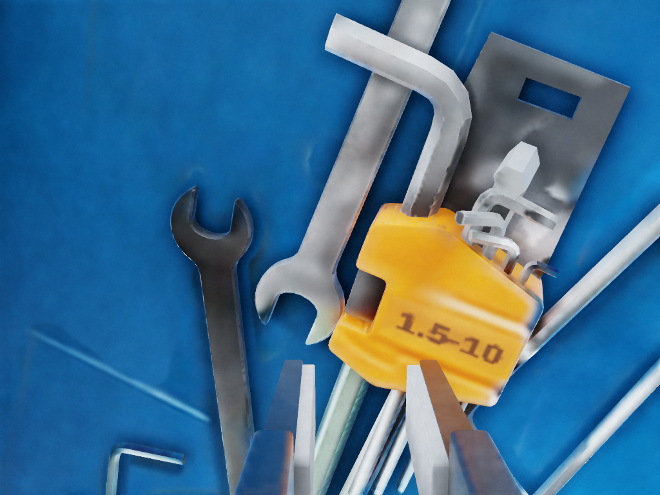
Check whether the distance from the camera to the small silver hex key at pixel column 127, row 449 exceeds 20 cm. Return a boolean.
true
Check whether the distance from the camera to the surface at column 622, row 264 exceeds 50 cm. Return a boolean.
false
Check whether the distance from the camera to the surface at column 356, row 164 exceeds 31 cm. Return a boolean.
false
Check whether the distance from the camera to the dark wrench at pixel column 221, row 263 exceeds 30 cm. Return a boolean.
false
Check whether the distance from the camera to the silver wrench at pixel column 363, row 149 exceeds 10 cm. Return a boolean.
true
Check whether the distance from the camera to the surface at column 425, row 343 exceeds 10 cm. Return a boolean.
true
